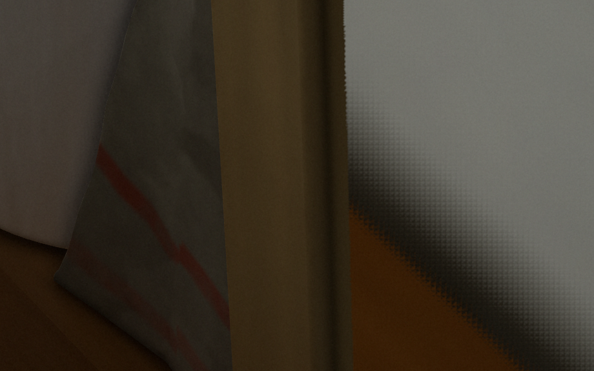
> Give me the range from the camera to the spot at pixel (172, 201).
A) 1.059 m
B) 0.655 m
C) 2.763 m
D) 1.710 m
A
> Guess how far the spot at pixel (525, 362) is from the lens.
A) 0.852 m
B) 0.222 m
C) 0.435 m
A
> I'm trying to figure out if the spot at pixel (47, 217) or the spot at pixel (419, 252) is closer to the camera. Which?
A) the spot at pixel (47, 217)
B) the spot at pixel (419, 252)
B
> how far away is the spot at pixel (515, 43) from the camera in this shot
A) 0.790 m
B) 1.478 m
A
> How far back from the lens is the spot at pixel (114, 293)?
A) 2.227 m
B) 1.124 m
C) 0.567 m
B
